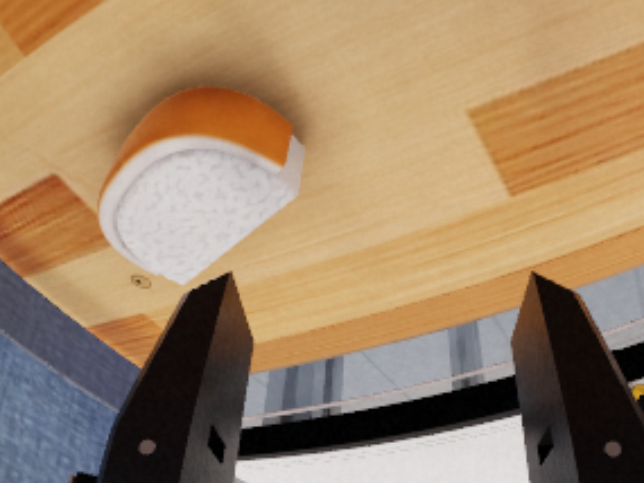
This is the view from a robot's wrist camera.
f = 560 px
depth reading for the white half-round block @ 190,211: 133 mm
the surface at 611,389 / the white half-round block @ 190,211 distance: 98 mm
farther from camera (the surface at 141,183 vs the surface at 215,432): the surface at 141,183
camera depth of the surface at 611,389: 79 mm
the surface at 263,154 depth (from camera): 119 mm
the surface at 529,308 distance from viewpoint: 101 mm
